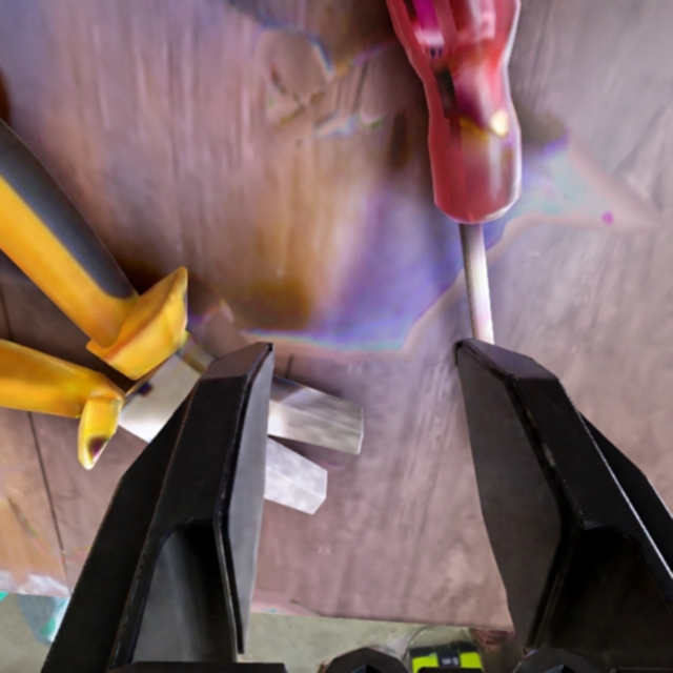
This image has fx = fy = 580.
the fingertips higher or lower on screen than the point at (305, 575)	Higher
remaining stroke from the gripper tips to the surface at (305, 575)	5.3 cm
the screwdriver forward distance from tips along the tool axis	3.2 cm
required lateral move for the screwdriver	Right
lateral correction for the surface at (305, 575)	Left
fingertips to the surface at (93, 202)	9.1 cm
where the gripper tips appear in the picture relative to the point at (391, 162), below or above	Below
